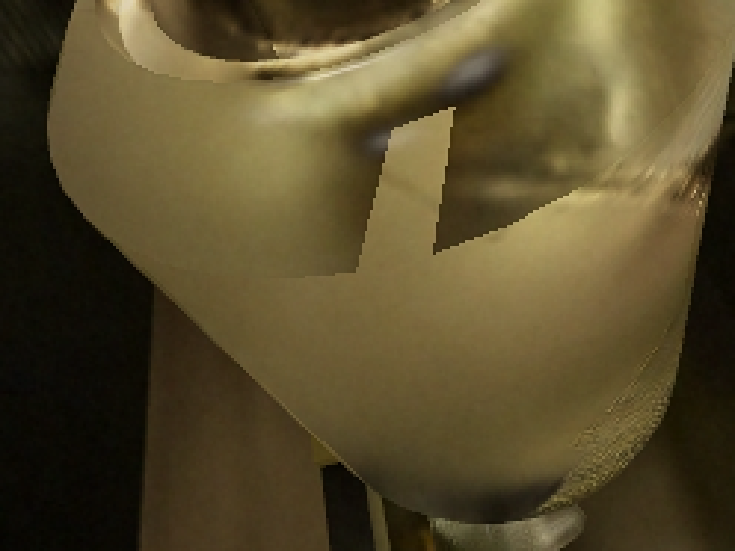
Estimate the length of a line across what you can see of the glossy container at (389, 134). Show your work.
Physical size ≈ 12.9 cm
Edges: (59, 63), (710, 182)
Size in pixels = √((710 − 59)² + (182 − 63)²) = 662 px
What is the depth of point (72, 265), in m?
0.279
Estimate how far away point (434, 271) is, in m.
0.107
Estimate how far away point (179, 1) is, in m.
0.162
